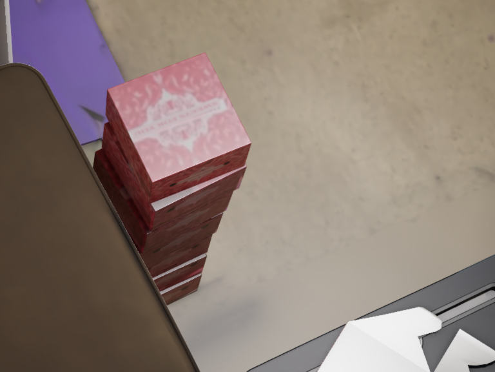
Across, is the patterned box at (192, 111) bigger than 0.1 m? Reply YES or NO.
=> YES
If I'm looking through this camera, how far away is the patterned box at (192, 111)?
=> 1.85 m
